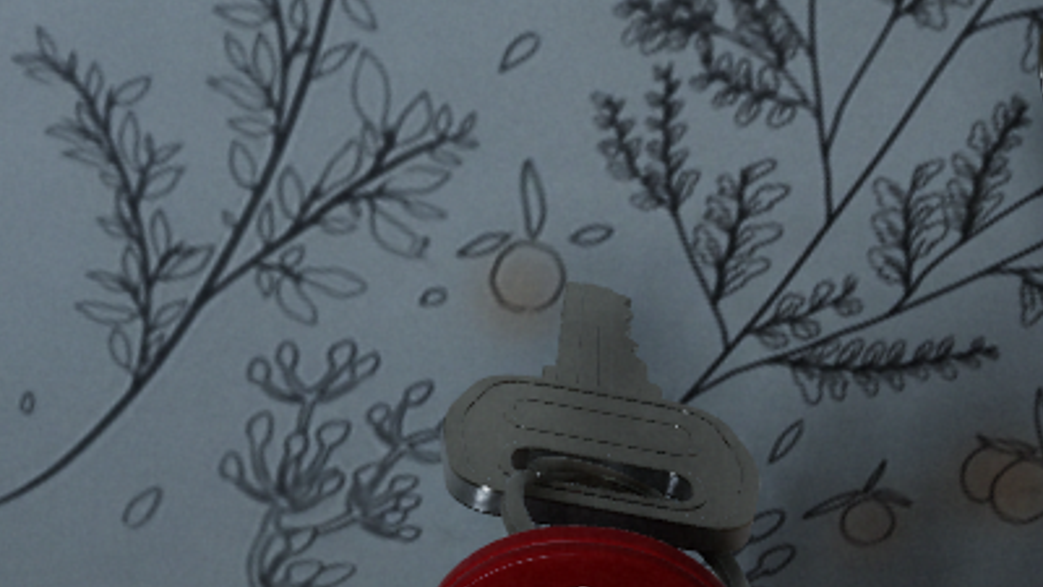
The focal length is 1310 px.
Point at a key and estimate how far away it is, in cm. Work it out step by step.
Position in the image: (556, 426)
Endpoints: (443, 465), (758, 475)
Apparent span = √((758 − 443)² + (475 − 465)²) = 315 px
Real span ≈ 2.5 cm
Distance = focal length × real span ÷ apparent span = 1310 × 2.5 ÷ 315 = 10.4 cm
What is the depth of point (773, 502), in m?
0.167
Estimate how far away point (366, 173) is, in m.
0.155
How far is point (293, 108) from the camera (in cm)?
15.3
